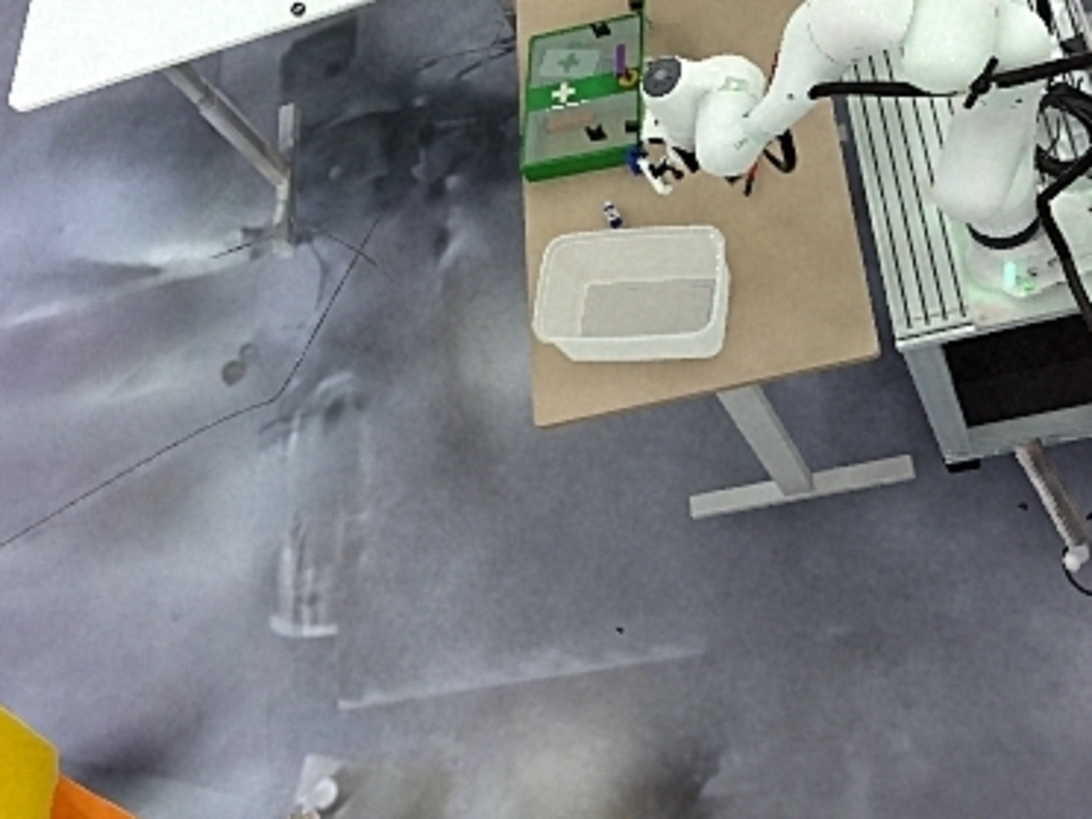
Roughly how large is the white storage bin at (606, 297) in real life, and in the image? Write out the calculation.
Actual size ≈ 33.0 cm
Opposite edges: (537, 293), (728, 293)
Apparent size = 728 − 537 = 191 px
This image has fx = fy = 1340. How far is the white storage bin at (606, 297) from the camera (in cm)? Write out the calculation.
Distance = focal length × actual size / apparent size = 1340 × 33.0 / 191 = 231.5 cm
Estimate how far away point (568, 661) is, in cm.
305.2
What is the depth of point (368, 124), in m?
4.071
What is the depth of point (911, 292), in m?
2.330
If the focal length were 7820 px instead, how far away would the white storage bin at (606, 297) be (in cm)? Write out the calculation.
Distance = focal length × actual size / apparent size = 7820 × 33.0 / 191 = 1351.1 cm
